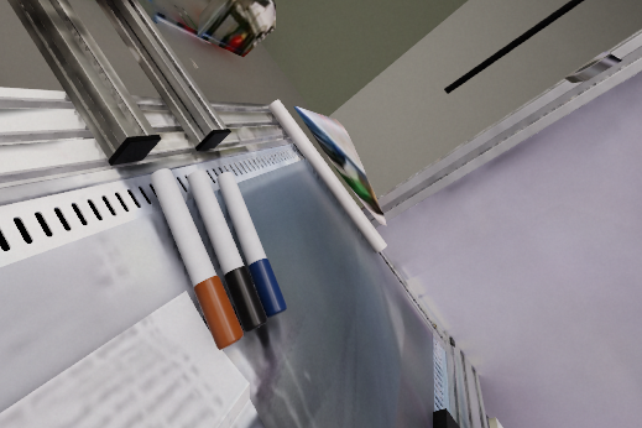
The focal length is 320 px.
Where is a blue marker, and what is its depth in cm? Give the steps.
Pixel: (262, 273)
Edges: (221, 173), (277, 314)
Apparent span = sqrt((277 - 221)**2 + (314 - 173)**2) = 152 px
Actual span ~ 14.1 cm
Depth = focal length * actual span / apparent span = 320 * 14.1 / 152 = 29.7 cm
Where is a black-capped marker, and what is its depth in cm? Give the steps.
Pixel: (241, 276)
Edges: (194, 171), (256, 327)
Apparent span = sqrt((256 - 194)**2 + (327 - 171)**2) = 168 px
Actual span ~ 13.9 cm
Depth = focal length * actual span / apparent span = 320 * 13.9 / 168 = 26.5 cm
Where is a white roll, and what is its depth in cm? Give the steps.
Pixel: (295, 131)
Edges: (272, 102), (382, 250)
Apparent span = sqrt((382 - 272)**2 + (250 - 102)**2) = 184 px
Actual span ~ 30.6 cm
Depth = focal length * actual span / apparent span = 320 * 30.6 / 184 = 53.2 cm
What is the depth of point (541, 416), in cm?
52.5
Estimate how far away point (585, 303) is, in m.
0.477
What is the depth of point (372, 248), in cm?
52.3
